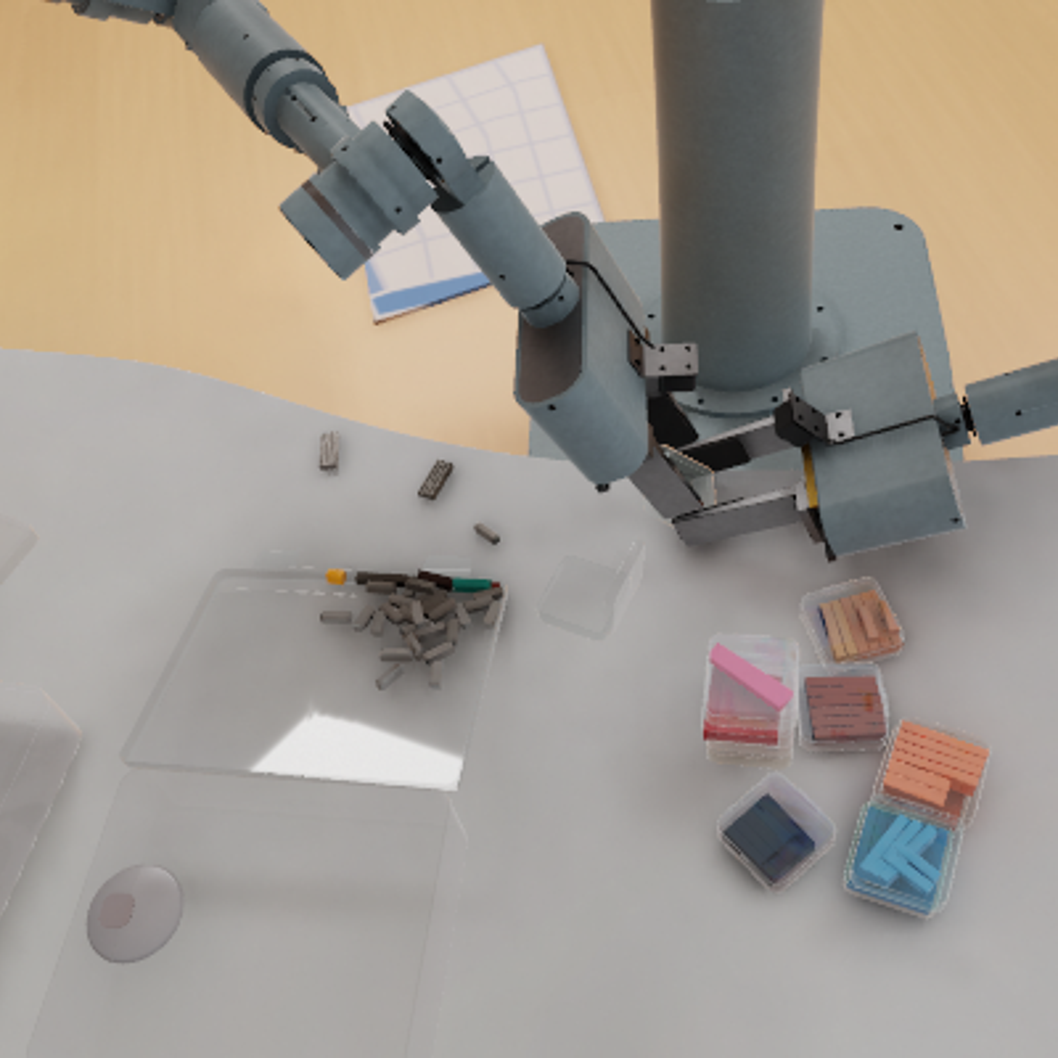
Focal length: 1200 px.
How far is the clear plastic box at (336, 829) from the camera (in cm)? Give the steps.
Real span ~ 22.5 cm
Edges: (116, 795), (465, 850)
Apparent span = sqrt((465 - 116)**2 + (850 - 795)**2) = 353 px
Depth = focal length * real span / apparent span = 1200 * 22.5 / 353 = 76.5 cm
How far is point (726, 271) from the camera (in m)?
1.291
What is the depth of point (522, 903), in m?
0.722
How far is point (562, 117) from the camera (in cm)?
236.7
